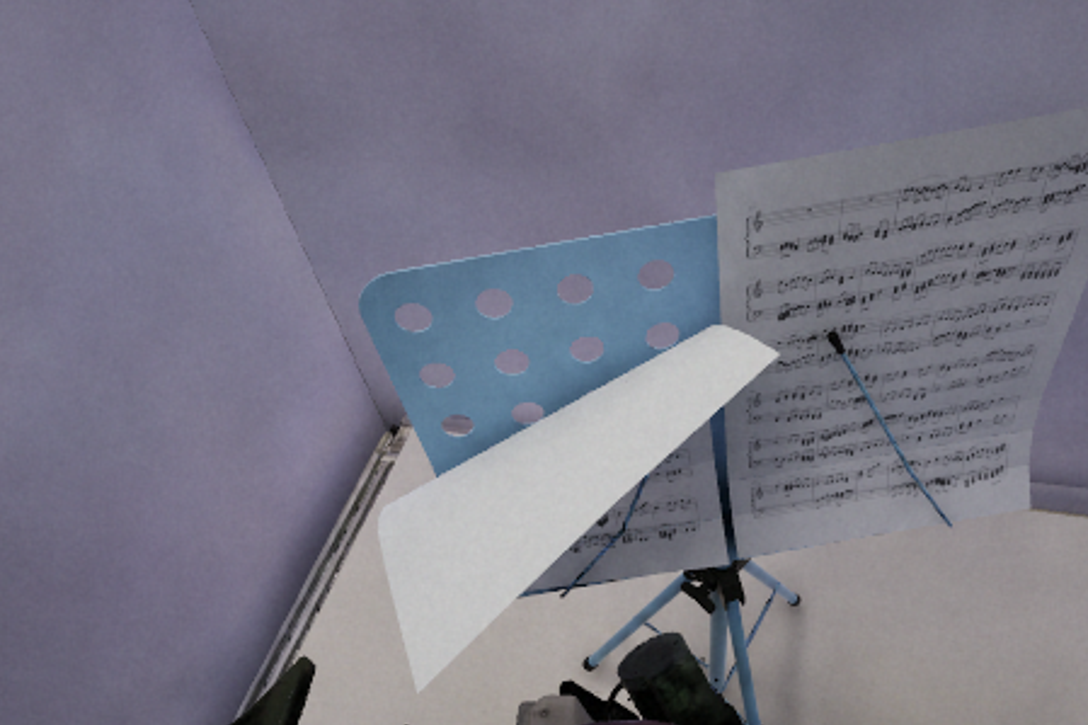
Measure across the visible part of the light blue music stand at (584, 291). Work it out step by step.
Real size ≈ 19.7 cm
Edge pixels: (392, 383), (716, 230)
Size in the image = √((716 − 392)² + (383 − 230)²) = 358 px
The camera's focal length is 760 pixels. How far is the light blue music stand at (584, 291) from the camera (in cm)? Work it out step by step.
Depth = focal length × real size / size in the image = 760 × 19.7 / 358 = 41.8 cm
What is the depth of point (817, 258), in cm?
39.9
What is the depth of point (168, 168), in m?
0.78
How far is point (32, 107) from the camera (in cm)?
63.7
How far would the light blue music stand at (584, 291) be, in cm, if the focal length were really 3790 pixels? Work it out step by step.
Depth = focal length × real size / size in the image = 3790 × 19.7 / 358 = 208.6 cm
